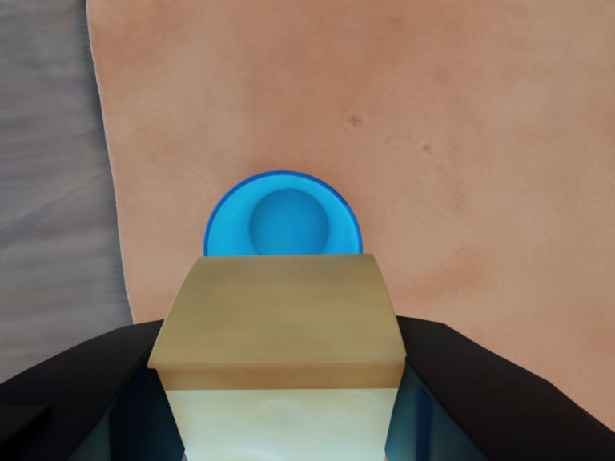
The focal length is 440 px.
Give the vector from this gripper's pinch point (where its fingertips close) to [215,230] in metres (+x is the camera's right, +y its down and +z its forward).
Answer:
(-0.021, -0.028, 0.036)

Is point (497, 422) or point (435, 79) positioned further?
point (435, 79)

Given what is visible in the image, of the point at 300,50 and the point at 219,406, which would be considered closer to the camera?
the point at 219,406

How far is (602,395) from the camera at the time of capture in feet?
0.590

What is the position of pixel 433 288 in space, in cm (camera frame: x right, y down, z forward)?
(4.9, 2.3, 17.3)

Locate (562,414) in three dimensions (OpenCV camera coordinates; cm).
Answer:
(2.6, 1.9, 4.6)

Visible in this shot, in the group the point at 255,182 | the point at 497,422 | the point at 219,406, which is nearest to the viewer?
the point at 497,422

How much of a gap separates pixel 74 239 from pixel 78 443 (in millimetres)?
146

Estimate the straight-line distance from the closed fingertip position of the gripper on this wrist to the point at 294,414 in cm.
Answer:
1.3

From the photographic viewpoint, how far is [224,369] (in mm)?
63

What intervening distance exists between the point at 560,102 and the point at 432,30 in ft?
0.181

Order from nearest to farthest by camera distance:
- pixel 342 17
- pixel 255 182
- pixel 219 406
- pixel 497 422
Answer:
pixel 497 422 < pixel 219 406 < pixel 255 182 < pixel 342 17

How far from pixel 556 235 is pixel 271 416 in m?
0.145

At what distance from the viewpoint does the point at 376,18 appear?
0.162 meters

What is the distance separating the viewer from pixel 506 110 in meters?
0.166

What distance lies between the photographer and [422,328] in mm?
76

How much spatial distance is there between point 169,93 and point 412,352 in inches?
5.40

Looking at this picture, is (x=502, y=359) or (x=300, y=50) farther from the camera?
(x=300, y=50)

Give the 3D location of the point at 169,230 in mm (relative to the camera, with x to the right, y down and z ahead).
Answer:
(-53, 0, 169)

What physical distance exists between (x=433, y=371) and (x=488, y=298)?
130 mm

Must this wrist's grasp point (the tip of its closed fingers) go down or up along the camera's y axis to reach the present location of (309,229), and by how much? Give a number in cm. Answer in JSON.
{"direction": "up", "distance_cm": 2.9}

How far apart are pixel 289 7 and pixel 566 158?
0.118m

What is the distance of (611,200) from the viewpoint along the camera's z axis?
0.171m

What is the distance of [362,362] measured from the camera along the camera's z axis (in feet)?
0.203

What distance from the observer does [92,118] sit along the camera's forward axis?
0.166 m

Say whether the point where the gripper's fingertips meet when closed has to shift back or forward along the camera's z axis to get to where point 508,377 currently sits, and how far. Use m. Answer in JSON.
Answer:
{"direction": "back", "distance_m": 0.031}

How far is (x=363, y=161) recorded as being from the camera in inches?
6.60
